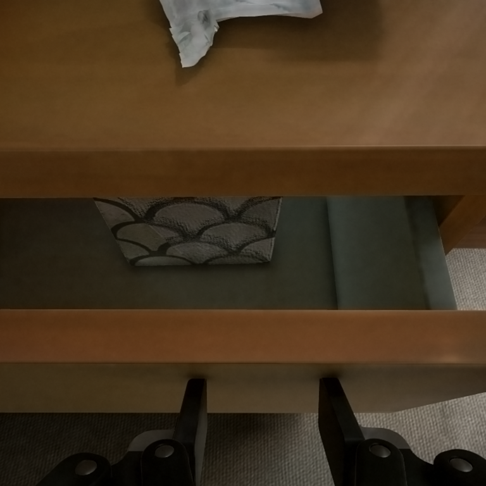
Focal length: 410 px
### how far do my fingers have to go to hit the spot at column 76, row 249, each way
14.5 centimeters to the left / 1.8 centimeters up / 19.0 centimeters forward

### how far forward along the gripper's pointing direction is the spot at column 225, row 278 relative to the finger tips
17.5 centimeters

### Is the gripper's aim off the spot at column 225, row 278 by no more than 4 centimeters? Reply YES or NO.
YES

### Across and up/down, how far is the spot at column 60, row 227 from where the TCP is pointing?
16.2 centimeters to the left / 3.5 centimeters up

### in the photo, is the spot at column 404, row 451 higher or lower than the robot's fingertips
lower

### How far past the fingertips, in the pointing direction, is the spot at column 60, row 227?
20.2 centimeters

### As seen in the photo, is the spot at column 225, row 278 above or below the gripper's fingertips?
above

